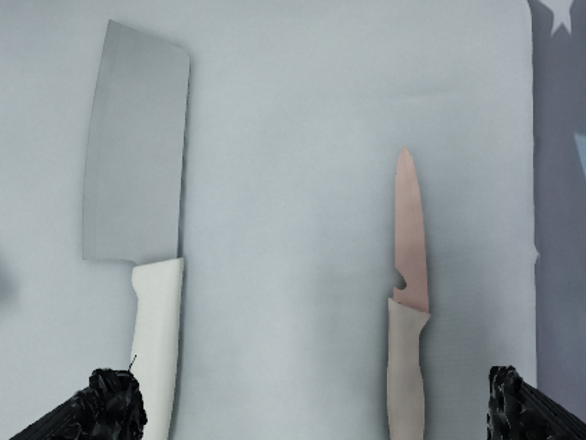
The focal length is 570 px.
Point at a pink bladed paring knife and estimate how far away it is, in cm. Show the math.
Position in the image: (405, 316)
Endpoints: (388, 305), (428, 306)
Apparent size = √((428 − 388)² + (306 − 305)²) = 40 px
Actual size ≈ 2.6 cm
Depth = focal length × actual size / apparent size = 570 × 2.6 / 40 = 37.0 cm
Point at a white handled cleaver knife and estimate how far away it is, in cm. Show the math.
Position in the image: (134, 146)
Endpoints: (82, 240), (177, 244)
Apparent size = √((177 − 82)² + (244 − 240)²) = 95 px
Actual size ≈ 6.3 cm
Depth = focal length × actual size / apparent size = 570 × 6.3 / 95 = 37.8 cm
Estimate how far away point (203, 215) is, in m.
0.378
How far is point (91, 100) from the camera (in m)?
0.379
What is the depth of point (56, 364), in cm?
37.4
